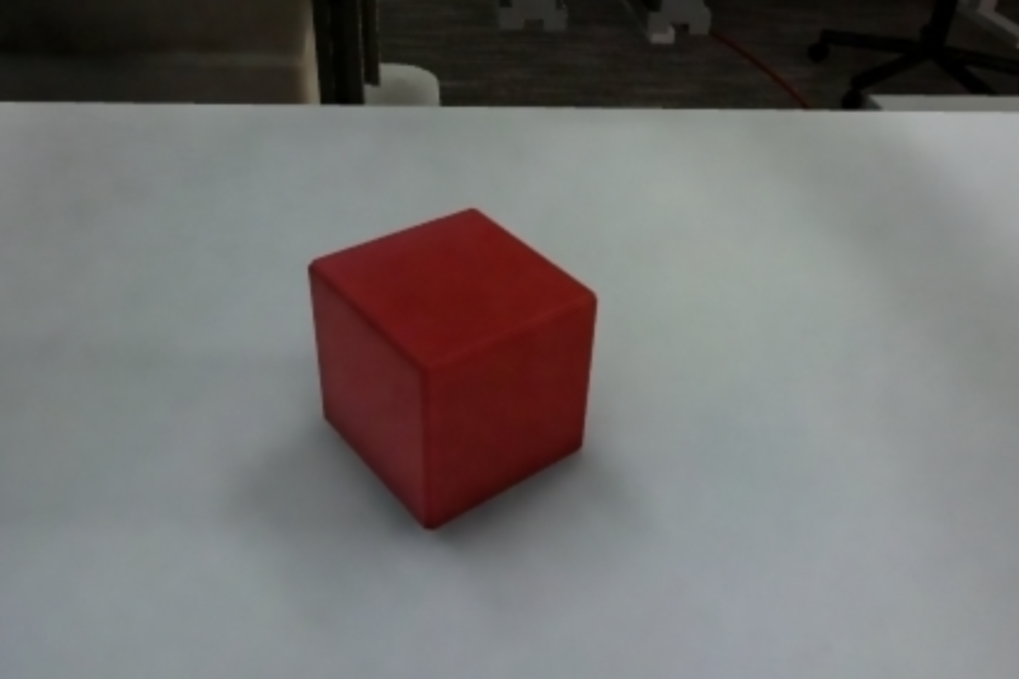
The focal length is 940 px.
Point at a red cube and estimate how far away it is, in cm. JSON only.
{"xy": [501, 379], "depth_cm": 20.6}
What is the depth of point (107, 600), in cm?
19.5
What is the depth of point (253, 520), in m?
0.216
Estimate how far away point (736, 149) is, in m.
0.403
